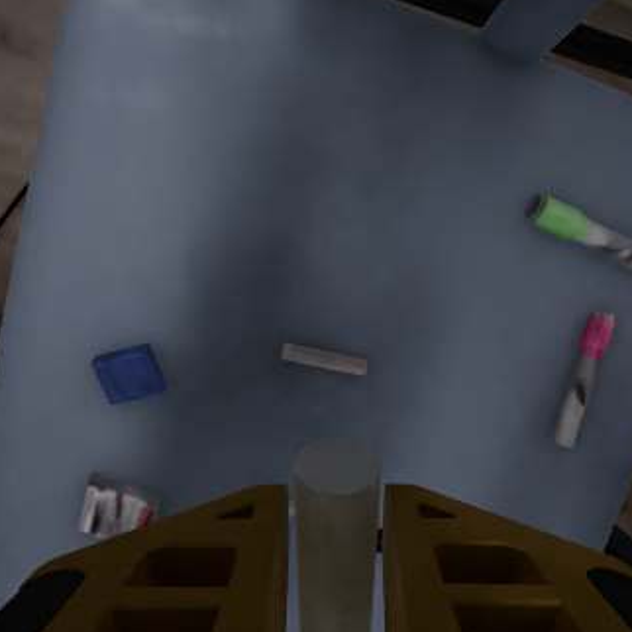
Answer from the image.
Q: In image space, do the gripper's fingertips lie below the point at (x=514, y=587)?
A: No.
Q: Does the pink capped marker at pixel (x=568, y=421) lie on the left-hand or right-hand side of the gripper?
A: I'd say right.
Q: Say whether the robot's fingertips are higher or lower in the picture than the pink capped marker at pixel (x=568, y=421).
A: The robot's fingertips are lower in the picture.
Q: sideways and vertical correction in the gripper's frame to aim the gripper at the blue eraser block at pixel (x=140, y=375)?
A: Shift 115 mm to the left and 124 mm down.
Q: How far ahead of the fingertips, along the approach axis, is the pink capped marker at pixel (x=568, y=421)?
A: 270 mm ahead.
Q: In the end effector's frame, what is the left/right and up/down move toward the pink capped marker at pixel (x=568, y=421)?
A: In the tool frame, pointing the fingers straight at the pink capped marker at pixel (x=568, y=421) calls for a shift of 162 mm to the right and 188 mm down.
